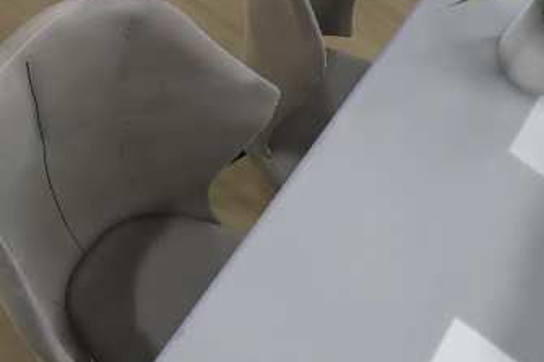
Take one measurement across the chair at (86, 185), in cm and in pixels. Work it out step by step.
Real span: about 33.2 cm
Endpoints: (1, 302), (201, 29)
Span in the image = sqrt((201 - 1)^2 + (302 - 29)^2) = 338 px
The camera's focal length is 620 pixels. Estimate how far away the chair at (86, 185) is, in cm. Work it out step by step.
Depth = focal length * real span / span in the image = 620 * 33.2 / 338 = 60.9 cm
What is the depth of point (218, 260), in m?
1.015
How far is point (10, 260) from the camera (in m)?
0.530
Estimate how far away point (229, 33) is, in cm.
171.2
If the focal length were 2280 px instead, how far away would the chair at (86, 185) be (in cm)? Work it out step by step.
Depth = focal length * real span / span in the image = 2280 * 33.2 / 338 = 224.0 cm
